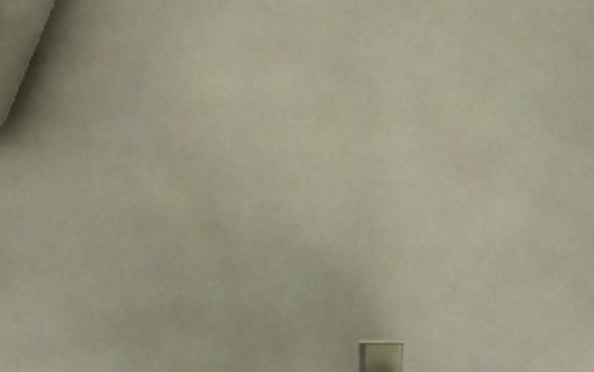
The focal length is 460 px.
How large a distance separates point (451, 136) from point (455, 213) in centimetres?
1.4

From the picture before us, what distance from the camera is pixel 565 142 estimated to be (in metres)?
0.077

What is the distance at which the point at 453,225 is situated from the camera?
78 millimetres

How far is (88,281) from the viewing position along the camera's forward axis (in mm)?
92

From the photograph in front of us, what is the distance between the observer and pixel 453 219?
79 mm

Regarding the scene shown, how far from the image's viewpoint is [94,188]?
9.6 cm

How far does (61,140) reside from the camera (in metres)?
0.100

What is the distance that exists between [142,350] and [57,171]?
0.118 feet

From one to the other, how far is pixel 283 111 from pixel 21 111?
1.86 inches

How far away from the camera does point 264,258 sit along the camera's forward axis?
0.280 ft

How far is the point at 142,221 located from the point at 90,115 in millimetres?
22

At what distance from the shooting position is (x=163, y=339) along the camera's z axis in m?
0.086

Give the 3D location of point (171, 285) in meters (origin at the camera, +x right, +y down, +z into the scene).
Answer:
(-0.021, 0.019, 0.088)

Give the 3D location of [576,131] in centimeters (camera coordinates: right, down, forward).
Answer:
(5.1, -1.0, 7.7)

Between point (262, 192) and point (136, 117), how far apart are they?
0.088 feet

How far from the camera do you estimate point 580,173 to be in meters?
0.075

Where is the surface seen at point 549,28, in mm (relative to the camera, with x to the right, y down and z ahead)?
(47, -29, 83)
